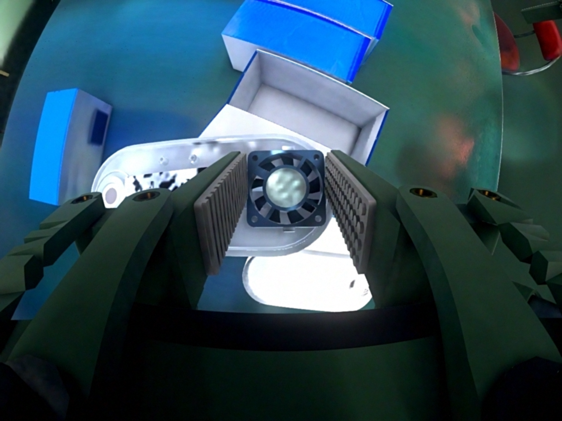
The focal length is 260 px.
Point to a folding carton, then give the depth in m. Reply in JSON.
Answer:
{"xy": [73, 159], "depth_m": 0.291}

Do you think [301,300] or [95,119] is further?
[95,119]

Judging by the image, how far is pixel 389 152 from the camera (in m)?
0.37

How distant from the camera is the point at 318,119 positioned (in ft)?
1.21

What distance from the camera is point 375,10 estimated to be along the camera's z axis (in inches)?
10.33

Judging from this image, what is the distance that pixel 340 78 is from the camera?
268 mm

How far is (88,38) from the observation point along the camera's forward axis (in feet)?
1.15

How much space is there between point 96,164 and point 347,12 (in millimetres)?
454

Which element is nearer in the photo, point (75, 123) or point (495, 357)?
point (495, 357)

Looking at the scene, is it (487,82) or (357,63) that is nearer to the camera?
(357,63)

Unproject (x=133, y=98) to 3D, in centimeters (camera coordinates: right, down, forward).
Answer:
(-25.6, -19.4, 36.2)

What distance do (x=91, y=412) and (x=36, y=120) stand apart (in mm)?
672

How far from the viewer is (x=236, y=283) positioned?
382 mm

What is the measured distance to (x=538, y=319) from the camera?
14mm

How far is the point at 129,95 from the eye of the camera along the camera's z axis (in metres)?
0.36

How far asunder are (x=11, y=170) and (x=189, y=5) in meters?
0.56

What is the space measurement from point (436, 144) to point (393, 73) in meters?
0.14

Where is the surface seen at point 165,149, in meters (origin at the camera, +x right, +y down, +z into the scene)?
(-0.069, -0.036, 0.140)
